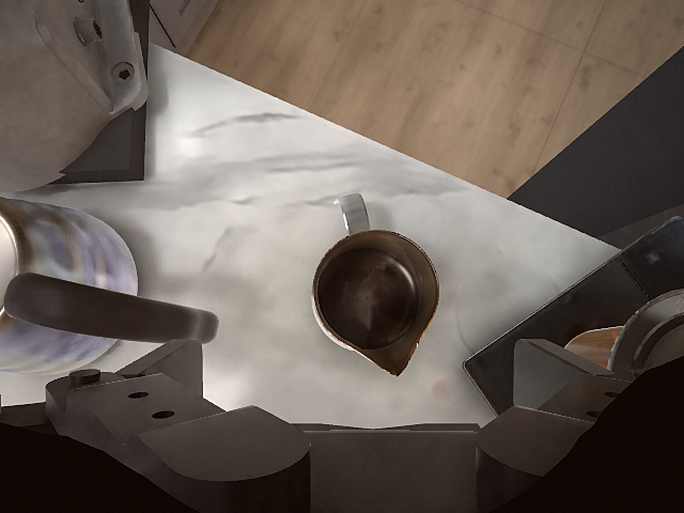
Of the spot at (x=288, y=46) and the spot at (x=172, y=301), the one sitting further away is the spot at (x=288, y=46).
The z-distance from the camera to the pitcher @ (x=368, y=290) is 331 millimetres.
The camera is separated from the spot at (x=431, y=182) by 349 millimetres.
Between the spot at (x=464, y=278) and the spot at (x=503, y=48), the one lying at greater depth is the spot at (x=503, y=48).
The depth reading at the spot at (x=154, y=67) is 366 millimetres.
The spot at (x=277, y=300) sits 335 millimetres from the camera.
